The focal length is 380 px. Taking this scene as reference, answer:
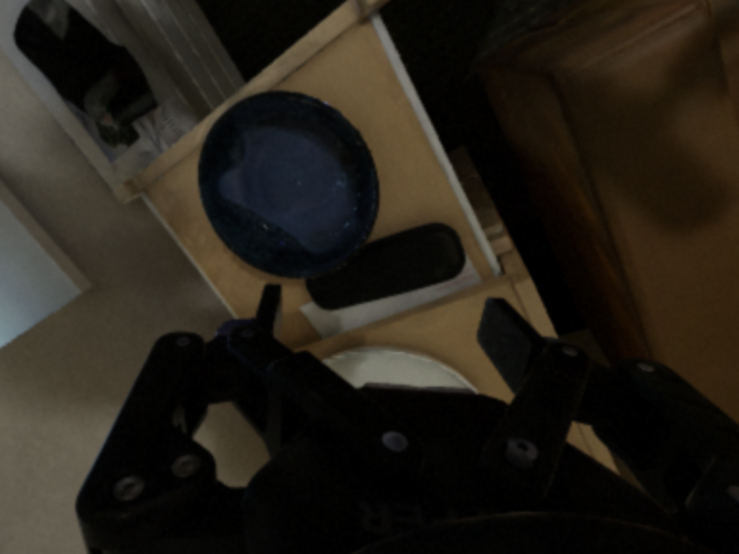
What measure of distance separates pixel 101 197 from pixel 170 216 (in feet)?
0.566

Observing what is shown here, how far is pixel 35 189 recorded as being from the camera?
1.411 ft

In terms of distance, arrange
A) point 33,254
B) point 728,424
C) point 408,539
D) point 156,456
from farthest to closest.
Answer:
1. point 33,254
2. point 728,424
3. point 156,456
4. point 408,539

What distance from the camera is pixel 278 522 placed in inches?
2.50

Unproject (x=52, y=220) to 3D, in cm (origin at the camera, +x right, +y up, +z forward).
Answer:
(-43.6, 7.6, 43.7)

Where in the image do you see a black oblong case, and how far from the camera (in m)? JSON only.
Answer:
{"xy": [414, 256], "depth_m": 0.414}

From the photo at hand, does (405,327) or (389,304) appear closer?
(405,327)

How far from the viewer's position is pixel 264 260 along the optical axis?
16.24 inches

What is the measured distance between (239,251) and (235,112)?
0.142 meters

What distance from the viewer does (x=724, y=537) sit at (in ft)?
0.277

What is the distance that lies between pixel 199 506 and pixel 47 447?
451 millimetres

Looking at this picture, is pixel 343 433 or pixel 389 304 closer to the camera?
pixel 343 433

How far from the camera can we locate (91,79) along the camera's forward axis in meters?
0.431

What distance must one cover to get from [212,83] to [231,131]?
0.466m

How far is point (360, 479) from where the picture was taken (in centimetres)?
7.5

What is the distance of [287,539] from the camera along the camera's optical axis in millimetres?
61

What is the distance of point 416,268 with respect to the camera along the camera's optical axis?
42.0cm

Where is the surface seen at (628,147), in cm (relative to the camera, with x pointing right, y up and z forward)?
(21.4, 11.4, 38.5)

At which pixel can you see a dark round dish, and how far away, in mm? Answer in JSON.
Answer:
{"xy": [285, 179], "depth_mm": 411}
